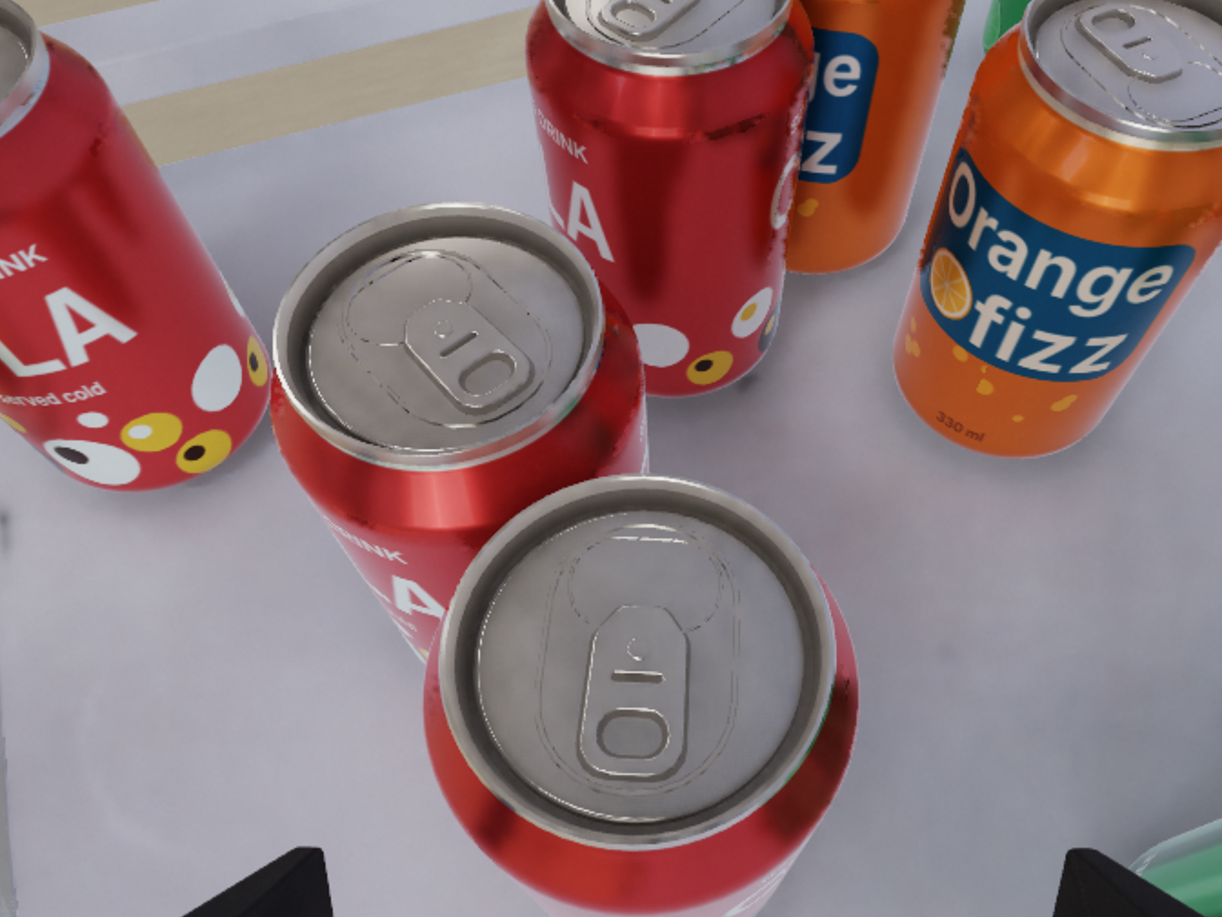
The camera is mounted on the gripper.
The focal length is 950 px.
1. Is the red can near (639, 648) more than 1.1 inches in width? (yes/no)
yes
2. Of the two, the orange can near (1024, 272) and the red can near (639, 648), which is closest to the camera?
the red can
